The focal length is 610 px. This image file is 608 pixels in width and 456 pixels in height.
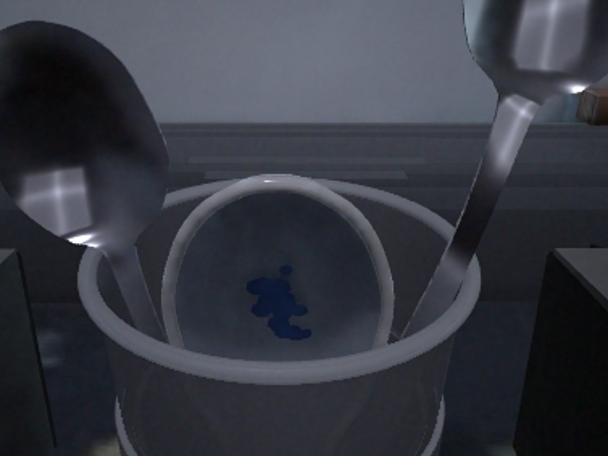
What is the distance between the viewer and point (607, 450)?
0.167 feet

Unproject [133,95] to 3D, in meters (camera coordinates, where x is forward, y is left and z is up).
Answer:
(0.108, 0.030, 0.023)

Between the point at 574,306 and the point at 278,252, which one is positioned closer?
the point at 574,306

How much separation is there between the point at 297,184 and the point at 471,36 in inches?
1.63

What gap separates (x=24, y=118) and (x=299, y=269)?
58 mm

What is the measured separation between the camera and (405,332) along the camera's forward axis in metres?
0.12

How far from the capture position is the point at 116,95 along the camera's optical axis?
110 mm

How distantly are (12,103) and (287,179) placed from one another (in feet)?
0.19

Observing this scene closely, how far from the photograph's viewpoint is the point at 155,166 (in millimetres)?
115

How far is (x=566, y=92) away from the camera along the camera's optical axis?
0.11 metres

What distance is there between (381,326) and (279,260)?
0.88 inches

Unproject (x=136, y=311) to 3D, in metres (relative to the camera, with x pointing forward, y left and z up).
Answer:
(0.121, 0.034, -0.017)

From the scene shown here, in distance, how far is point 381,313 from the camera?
0.11 metres

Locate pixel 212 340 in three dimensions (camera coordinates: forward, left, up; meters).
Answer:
(0.121, 0.019, -0.023)

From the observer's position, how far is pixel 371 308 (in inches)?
4.39

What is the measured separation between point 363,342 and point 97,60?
0.07 metres

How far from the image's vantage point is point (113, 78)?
10.8 centimetres

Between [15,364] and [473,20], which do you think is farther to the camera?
[473,20]

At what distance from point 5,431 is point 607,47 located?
0.11 metres

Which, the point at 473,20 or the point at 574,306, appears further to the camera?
the point at 473,20

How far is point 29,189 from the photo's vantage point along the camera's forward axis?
116mm
